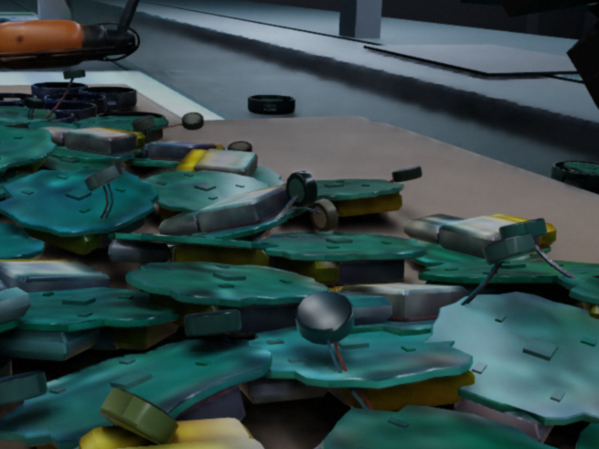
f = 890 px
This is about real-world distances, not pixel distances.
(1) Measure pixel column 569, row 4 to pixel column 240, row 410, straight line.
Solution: About 19.1 centimetres.
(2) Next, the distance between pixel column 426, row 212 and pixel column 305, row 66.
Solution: About 70.9 centimetres.
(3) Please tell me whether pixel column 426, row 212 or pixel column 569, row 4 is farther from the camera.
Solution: Pixel column 569, row 4.
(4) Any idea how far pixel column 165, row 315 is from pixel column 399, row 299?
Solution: About 2.8 centimetres.
